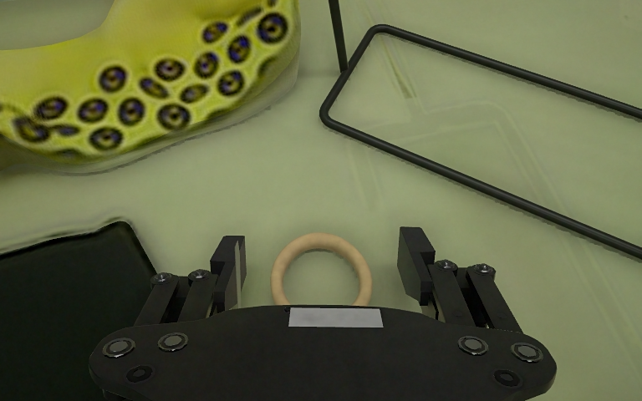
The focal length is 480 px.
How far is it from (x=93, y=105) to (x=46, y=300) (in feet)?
0.308

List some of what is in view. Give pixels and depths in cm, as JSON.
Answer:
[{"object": "black wire rack", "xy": [635, 112], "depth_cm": 22.0}, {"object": "beige ring", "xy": [341, 246], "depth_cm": 18.2}]

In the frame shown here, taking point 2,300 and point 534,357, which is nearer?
point 534,357

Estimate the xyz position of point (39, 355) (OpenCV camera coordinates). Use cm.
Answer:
(-8.8, 4.9, 15.1)

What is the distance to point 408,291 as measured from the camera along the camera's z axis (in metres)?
0.147

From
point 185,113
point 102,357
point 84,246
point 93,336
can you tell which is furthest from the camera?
point 185,113

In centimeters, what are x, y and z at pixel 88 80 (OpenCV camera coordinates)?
(-10.7, -5.5, 22.2)

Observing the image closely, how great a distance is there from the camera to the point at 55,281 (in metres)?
0.169

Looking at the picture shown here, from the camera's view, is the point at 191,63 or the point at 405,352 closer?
the point at 405,352

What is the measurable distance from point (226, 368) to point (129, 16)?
205 mm

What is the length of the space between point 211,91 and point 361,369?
16.3cm

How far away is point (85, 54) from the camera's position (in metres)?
0.226

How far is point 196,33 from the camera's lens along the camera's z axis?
23.8 cm

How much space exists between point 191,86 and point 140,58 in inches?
1.18

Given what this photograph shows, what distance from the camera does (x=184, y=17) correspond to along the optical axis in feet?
0.793

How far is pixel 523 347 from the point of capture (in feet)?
0.315

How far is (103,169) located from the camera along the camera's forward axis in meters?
0.205

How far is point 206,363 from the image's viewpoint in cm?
9.1
